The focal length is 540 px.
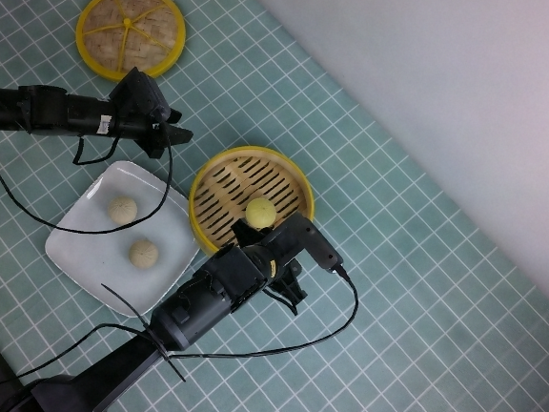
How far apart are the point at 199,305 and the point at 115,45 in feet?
2.261

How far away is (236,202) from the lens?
3.206 feet

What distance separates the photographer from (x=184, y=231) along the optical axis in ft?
3.257

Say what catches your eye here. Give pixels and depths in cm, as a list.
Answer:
- bamboo steamer lid (116,38): 106.8 cm
- yellow bun (263,213): 93.8 cm

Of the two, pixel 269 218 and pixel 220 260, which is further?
pixel 269 218

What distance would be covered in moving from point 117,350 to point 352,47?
673 mm

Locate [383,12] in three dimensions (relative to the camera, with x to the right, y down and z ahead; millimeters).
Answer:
(169, -300, 841)

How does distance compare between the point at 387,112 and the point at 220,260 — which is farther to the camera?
the point at 387,112

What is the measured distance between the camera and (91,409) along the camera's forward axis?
54.0cm

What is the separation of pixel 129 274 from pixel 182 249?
4.10 inches

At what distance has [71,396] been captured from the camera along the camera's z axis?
1.780ft

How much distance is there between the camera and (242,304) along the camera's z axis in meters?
0.599

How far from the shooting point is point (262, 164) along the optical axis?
3.310 feet

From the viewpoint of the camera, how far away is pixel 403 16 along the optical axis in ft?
2.656

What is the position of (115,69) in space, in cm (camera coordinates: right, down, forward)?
(-31.6, -27.2, 106.7)

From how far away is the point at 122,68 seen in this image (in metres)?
1.067

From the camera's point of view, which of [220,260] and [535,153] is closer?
[220,260]

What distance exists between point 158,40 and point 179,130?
0.308 meters
